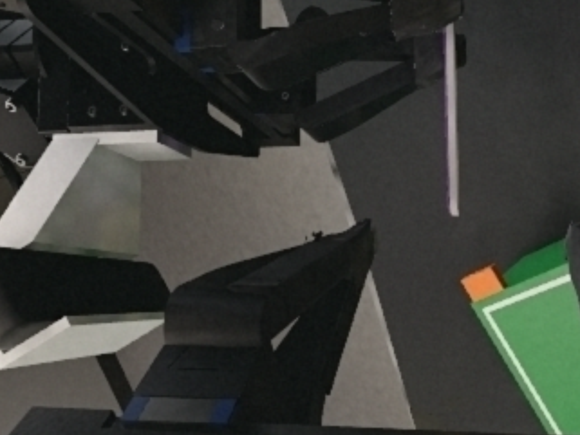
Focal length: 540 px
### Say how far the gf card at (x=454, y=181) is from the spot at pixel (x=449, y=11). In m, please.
That's roughly 0.057 metres.

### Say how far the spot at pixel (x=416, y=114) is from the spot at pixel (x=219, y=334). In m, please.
That's roughly 0.389 metres.

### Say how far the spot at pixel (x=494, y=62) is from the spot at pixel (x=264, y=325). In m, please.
That's roughly 0.353 metres.

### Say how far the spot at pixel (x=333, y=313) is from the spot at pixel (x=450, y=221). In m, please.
That's roughly 0.348 metres.

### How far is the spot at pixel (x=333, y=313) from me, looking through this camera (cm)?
About 14.6 centimetres.

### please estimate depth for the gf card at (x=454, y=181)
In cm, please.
17.9 centimetres from the camera.

